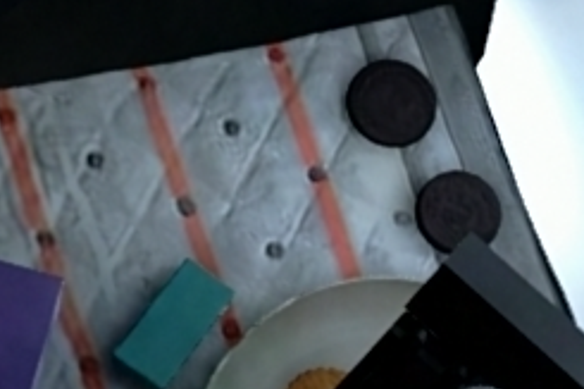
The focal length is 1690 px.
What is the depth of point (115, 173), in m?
0.816
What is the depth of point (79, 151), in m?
0.814
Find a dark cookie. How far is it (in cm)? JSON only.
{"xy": [444, 208], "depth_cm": 83.4}
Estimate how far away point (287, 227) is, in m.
0.828
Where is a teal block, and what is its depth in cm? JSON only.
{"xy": [172, 342], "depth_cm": 78.2}
